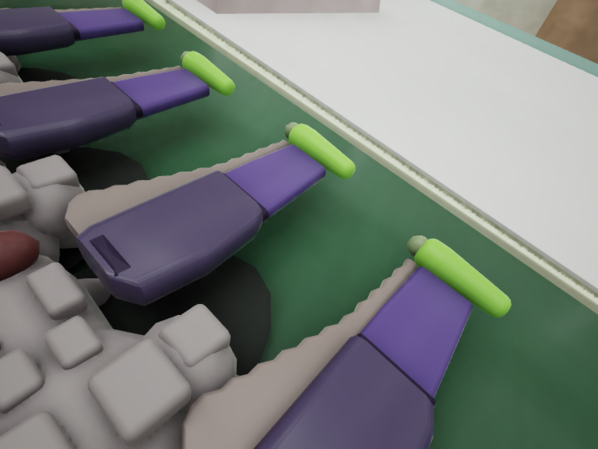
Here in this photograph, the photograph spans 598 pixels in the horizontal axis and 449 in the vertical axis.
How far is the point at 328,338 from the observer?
4.58 inches

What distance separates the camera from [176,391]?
0.297 feet

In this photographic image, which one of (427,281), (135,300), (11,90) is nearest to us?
(135,300)

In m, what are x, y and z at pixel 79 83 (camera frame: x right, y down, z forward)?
(-0.101, -0.065, 0.174)

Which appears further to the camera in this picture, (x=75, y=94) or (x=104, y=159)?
(x=104, y=159)

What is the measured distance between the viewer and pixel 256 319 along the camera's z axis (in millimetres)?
146

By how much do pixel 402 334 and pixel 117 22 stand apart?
248mm

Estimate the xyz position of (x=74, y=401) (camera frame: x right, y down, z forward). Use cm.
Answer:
(-5.2, 4.1, 8.8)

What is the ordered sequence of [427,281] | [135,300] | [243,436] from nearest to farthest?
[243,436] → [135,300] → [427,281]

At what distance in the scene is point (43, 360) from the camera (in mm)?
95

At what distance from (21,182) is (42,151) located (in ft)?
0.083

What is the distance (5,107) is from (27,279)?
0.084m

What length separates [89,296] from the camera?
12.4 centimetres

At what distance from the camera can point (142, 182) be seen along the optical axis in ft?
0.474

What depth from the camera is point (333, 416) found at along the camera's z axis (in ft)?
0.313

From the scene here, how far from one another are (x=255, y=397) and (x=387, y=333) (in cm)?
4.7

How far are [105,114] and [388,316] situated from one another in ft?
0.468

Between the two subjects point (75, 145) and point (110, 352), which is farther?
point (75, 145)

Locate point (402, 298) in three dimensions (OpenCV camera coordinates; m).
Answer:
(0.036, 0.026, 0.133)

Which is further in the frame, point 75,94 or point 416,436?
point 75,94

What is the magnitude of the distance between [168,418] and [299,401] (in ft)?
0.106

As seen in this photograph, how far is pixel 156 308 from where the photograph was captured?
14.0 cm

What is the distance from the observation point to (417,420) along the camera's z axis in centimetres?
10.0
